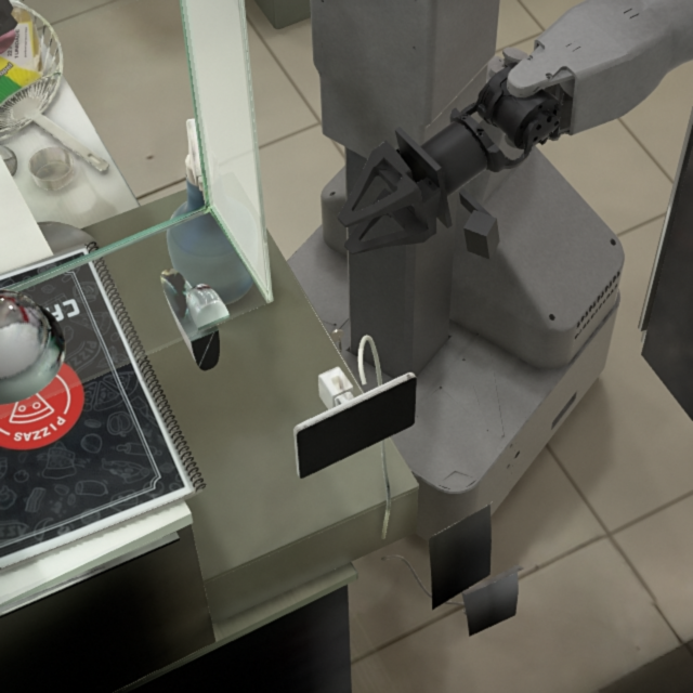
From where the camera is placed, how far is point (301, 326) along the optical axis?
1.720 metres

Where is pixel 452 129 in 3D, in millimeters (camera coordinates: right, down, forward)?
(103, -211, 1532)

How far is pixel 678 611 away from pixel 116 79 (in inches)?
61.46

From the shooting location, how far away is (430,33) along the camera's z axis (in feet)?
5.985

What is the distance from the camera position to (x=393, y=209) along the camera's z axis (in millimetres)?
1494

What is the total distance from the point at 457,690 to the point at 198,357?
140.8 centimetres

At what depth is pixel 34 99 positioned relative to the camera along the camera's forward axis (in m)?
2.051

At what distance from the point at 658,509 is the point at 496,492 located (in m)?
0.314

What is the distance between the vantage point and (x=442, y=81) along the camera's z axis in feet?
6.282

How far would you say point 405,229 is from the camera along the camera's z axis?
1551mm

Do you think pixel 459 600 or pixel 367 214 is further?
pixel 459 600

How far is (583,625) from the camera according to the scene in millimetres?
2537

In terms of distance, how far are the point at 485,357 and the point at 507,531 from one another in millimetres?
312

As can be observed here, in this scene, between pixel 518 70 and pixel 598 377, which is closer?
pixel 518 70

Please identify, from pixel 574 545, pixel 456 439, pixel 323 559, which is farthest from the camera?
pixel 574 545

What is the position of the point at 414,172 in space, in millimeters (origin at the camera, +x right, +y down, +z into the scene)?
(67, -171, 1548)

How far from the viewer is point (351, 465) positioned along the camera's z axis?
5.318ft
